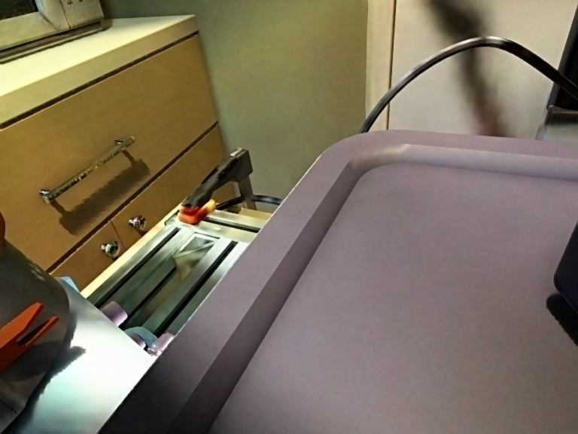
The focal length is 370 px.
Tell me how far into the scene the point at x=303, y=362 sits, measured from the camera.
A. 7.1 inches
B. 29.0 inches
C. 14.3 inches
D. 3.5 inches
D.
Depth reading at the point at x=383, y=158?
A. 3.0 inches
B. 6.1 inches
B.
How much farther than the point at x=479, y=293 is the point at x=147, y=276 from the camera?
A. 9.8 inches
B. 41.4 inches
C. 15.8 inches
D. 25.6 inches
A.
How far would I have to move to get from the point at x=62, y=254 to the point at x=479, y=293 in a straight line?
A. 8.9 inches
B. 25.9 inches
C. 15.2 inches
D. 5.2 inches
B.
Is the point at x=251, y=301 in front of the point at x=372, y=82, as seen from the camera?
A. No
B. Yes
B.
